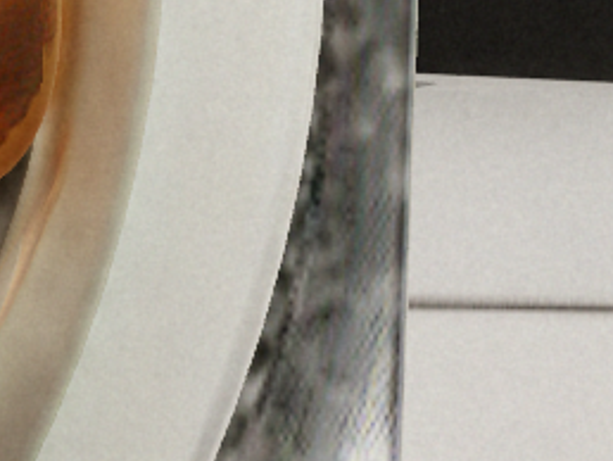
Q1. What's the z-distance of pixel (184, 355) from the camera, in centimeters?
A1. Around 13.5 cm.

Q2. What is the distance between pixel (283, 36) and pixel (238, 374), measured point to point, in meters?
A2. Around 0.030 m.

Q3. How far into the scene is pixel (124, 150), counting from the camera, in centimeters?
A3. Around 13.9 cm.

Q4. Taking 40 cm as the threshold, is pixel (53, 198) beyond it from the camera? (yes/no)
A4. No.

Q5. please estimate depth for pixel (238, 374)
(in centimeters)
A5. Around 13.7 cm.

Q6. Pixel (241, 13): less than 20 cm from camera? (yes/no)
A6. Yes.

